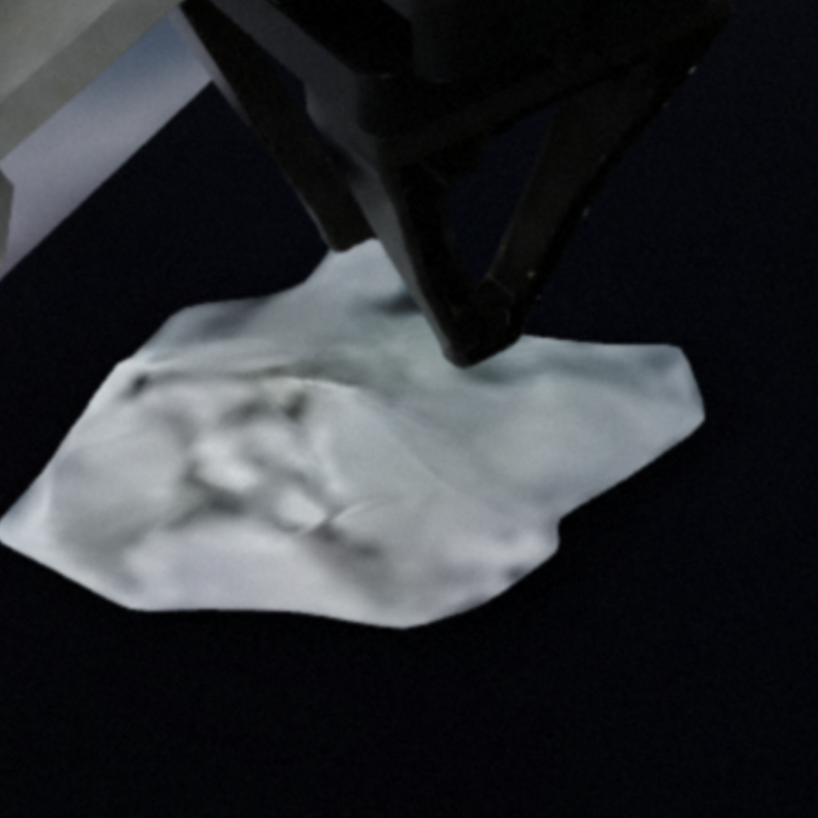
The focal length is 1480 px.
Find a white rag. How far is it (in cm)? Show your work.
Location: (227, 505)
Endpoints: (84, 412), (664, 452)
Size in the image = √((664 − 84)² + (452 − 412)²) = 581 px
Real size ≈ 14.0 cm
Distance = focal length × real size ÷ size in the image = 1480 × 14.0 ÷ 581 = 35.7 cm
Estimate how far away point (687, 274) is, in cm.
40.3
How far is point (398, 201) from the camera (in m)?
0.20
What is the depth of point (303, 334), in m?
0.38
